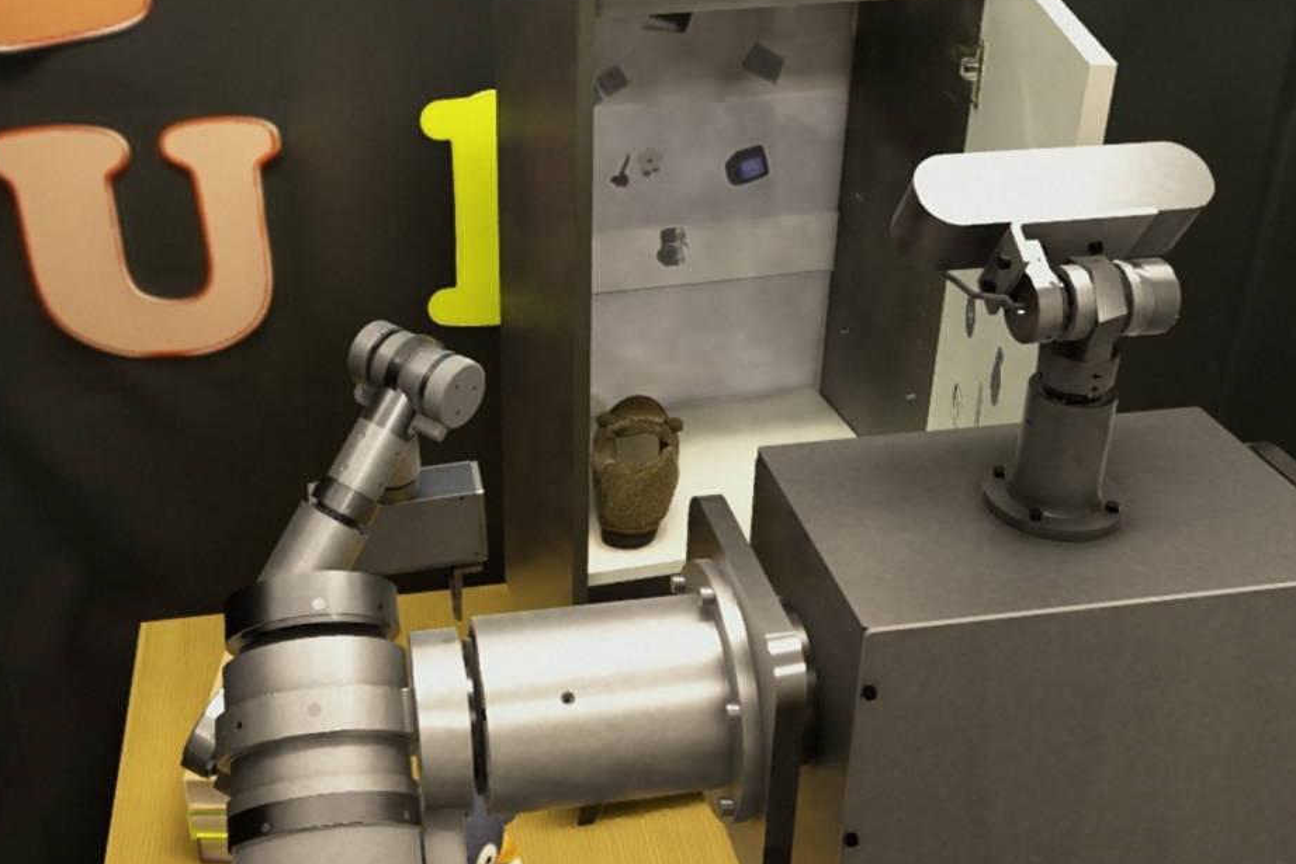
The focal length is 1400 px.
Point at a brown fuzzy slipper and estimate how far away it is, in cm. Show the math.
Pixel: (640, 436)
Endpoints: (591, 469), (680, 475)
Span in the image = √((680 − 591)² + (475 − 469)²) = 89 px
Actual span ≈ 8.9 cm
Distance = focal length × actual span / span in the image = 1400 × 8.9 / 89 = 140.0 cm
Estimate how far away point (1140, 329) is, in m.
0.68
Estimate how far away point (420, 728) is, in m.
0.69
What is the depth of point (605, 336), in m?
1.59
